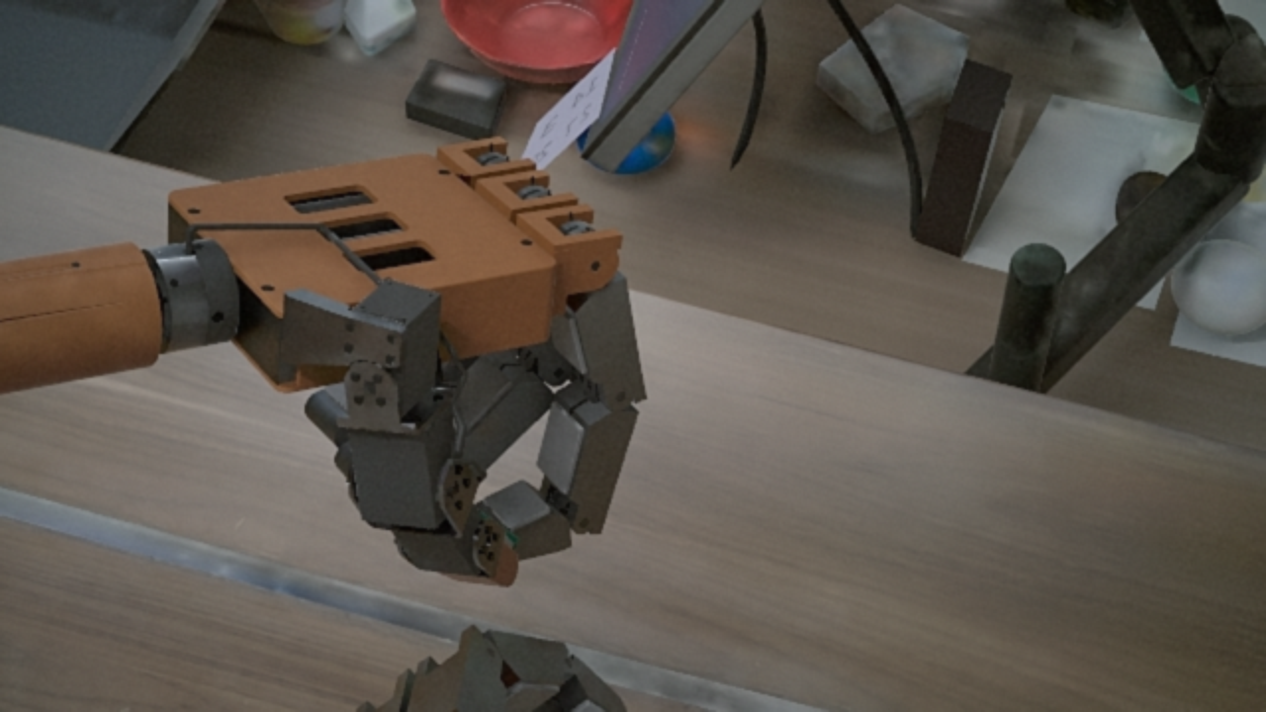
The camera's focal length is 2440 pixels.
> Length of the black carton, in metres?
0.14
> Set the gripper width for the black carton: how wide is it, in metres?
0.04
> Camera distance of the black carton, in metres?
1.70
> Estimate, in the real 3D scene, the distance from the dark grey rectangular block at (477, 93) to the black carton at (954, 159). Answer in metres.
0.36
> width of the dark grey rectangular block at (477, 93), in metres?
0.07
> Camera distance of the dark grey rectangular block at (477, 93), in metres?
1.82
